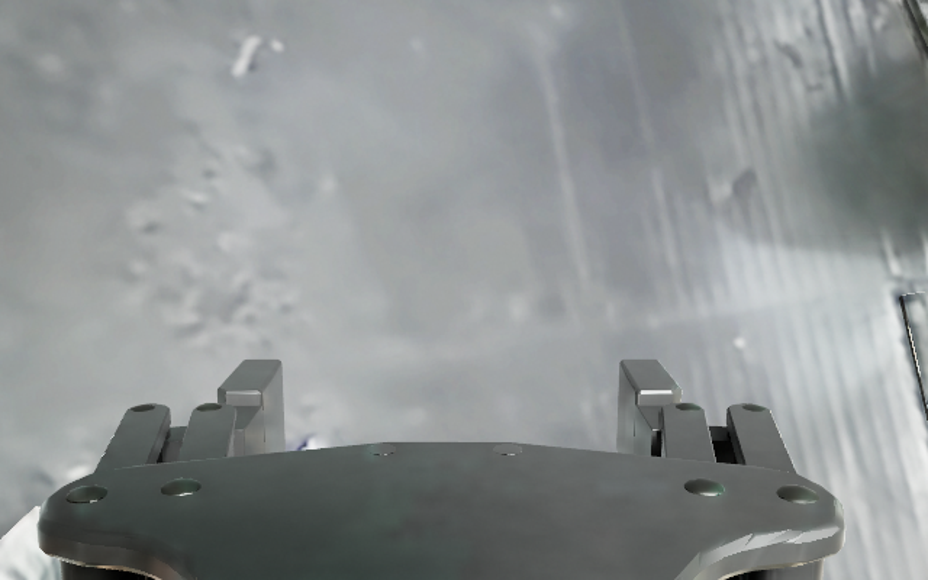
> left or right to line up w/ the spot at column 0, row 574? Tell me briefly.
Pretty sure it's left.
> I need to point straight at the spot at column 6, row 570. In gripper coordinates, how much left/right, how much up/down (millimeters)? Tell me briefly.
Move 166 mm to the left and 114 mm down.
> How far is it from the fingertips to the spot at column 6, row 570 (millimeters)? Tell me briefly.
252 mm, roughly.
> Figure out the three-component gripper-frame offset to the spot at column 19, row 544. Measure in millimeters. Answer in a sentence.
It needs 168 mm to the left, 111 mm down and 167 mm forward.
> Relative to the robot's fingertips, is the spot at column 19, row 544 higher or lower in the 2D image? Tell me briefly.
In the 2D image, the spot at column 19, row 544 appears lower than the robot's fingertips.
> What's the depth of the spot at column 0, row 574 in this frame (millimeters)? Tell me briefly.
I'd estimate 345 mm.
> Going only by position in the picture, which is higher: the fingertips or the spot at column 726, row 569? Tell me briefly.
In the picture, the fingertips appear higher than the spot at column 726, row 569.
